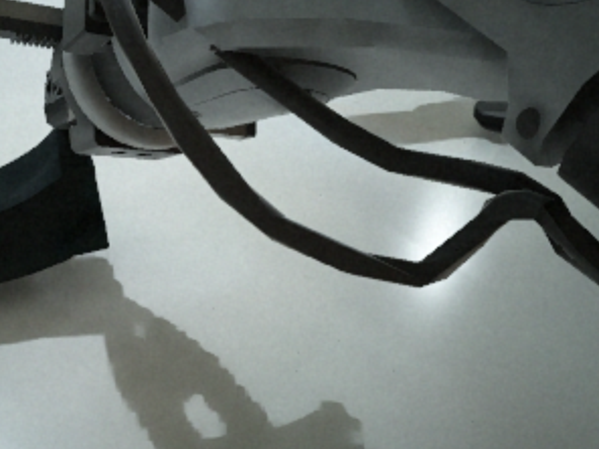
Operator: Given point (207, 29) and point (177, 100), return the one closer to the camera.
A. point (207, 29)
B. point (177, 100)
Robot: B. point (177, 100)
Operator: depth of point (260, 69)
A. 25 centimetres
B. 8 centimetres
C. 14 centimetres
D. 4 centimetres
Robot: C. 14 centimetres
Operator: what is distance between point (177, 100) and point (260, 69)
A. 4 centimetres
B. 5 centimetres
C. 8 centimetres
D. 11 centimetres
Robot: A. 4 centimetres
Operator: depth of point (553, 233)
A. 22 centimetres
B. 7 centimetres
C. 12 centimetres
D. 4 centimetres
Robot: C. 12 centimetres
Operator: distance camera point (27, 37)
A. 22 centimetres
B. 12 centimetres
Robot: A. 22 centimetres
Operator: Say how far point (482, 118) is from point (27, 37).
A. 70 centimetres
B. 41 centimetres
Robot: B. 41 centimetres
Operator: What is the distance between point (207, 29) and point (539, 211), measured point to point?
A. 4 centimetres
B. 3 centimetres
C. 2 centimetres
D. 7 centimetres
Robot: D. 7 centimetres
